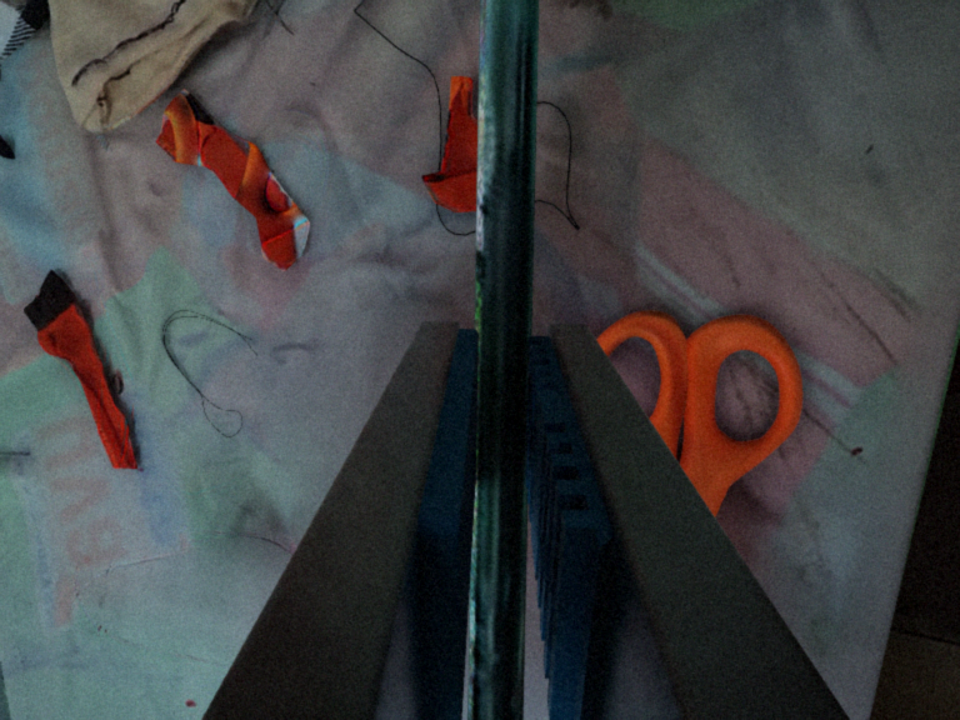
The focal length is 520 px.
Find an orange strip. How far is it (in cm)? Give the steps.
Position in the image: (63, 308)
Endpoints: (41, 285), (129, 468)
Size in pixels = √((129 - 41)² + (468 - 285)²) = 203 px
Real size ≈ 8.8 cm
Distance = focal length × real size / size in pixels = 520 × 8.8 / 203 = 22.5 cm
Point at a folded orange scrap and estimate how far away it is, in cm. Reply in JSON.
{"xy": [234, 156], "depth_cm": 19.9}
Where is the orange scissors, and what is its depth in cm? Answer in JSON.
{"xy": [694, 368], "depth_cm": 16.0}
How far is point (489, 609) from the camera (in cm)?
7.7
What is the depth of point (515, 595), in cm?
7.8
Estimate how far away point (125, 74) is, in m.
0.201
